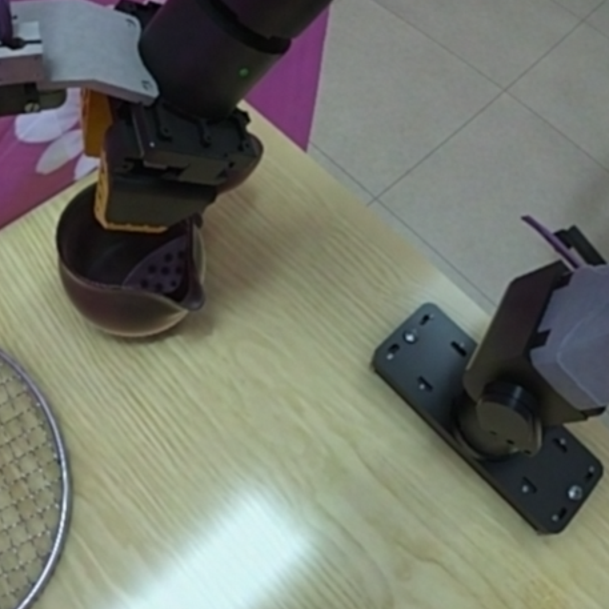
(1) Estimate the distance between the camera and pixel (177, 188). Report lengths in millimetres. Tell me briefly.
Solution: Somewhere near 284 mm.
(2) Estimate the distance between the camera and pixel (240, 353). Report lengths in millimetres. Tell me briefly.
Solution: Somewhere near 465 mm.
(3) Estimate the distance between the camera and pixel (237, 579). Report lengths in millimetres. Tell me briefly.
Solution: Somewhere near 393 mm.
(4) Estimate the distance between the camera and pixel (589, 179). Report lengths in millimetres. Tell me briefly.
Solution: Somewhere near 1552 mm.
